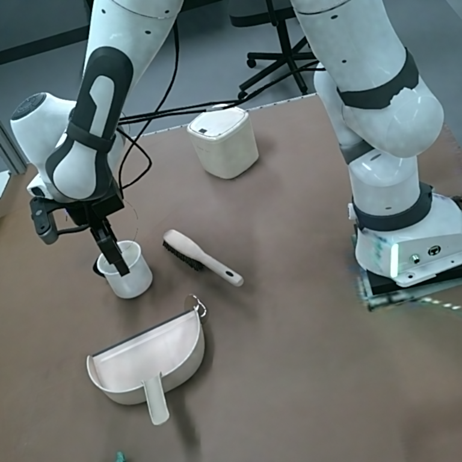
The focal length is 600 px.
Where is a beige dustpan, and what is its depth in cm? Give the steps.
Position in the image: (166, 353)
Edges: (109, 397), (203, 353)
Size in pixels = √((203 − 109)² + (397 − 353)²) = 104 px
Real size ≈ 18.1 cm
Distance from the camera = focal length × real size / size in pixels = 600 × 18.1 / 104 = 104.4 cm
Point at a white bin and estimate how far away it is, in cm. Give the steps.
Position in the image: (220, 139)
Edges: (196, 150), (254, 137)
Size in pixels = √((254 − 196)² + (150 − 137)²) = 59 px
Real size ≈ 14.7 cm
Distance from the camera = focal length × real size / size in pixels = 600 × 14.7 / 59 = 149.5 cm
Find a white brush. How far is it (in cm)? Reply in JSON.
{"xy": [175, 243], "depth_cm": 127.6}
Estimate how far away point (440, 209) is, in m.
1.037
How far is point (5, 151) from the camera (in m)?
1.724
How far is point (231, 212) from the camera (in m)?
1.373
